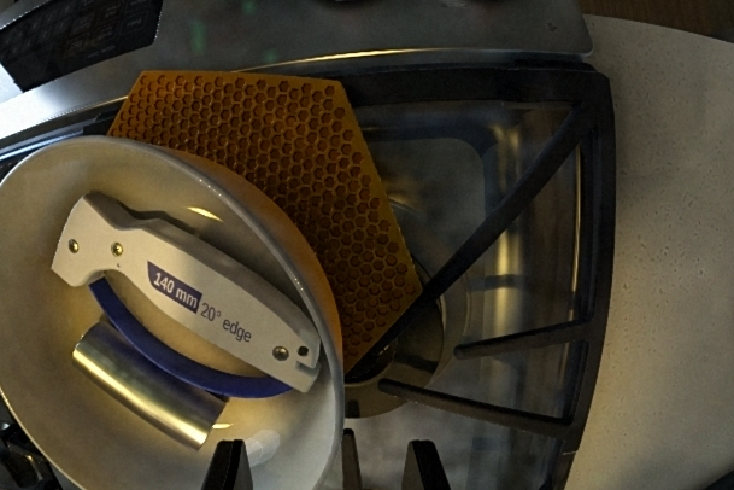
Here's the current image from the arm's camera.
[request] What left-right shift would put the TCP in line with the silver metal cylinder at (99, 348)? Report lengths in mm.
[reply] Estimate: 112 mm left.
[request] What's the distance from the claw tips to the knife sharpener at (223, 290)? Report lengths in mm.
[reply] Something like 85 mm.
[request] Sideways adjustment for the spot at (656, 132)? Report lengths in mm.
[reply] Roughly 203 mm right for the spot at (656, 132).
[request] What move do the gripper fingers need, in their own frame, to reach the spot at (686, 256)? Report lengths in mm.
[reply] Move the gripper 243 mm right, 28 mm up and 107 mm forward.
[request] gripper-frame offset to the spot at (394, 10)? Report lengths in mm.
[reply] The spot at (394, 10) is 33 mm right, 151 mm up and 110 mm forward.
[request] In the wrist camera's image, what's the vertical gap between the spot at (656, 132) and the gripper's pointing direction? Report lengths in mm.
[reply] Go 106 mm up.
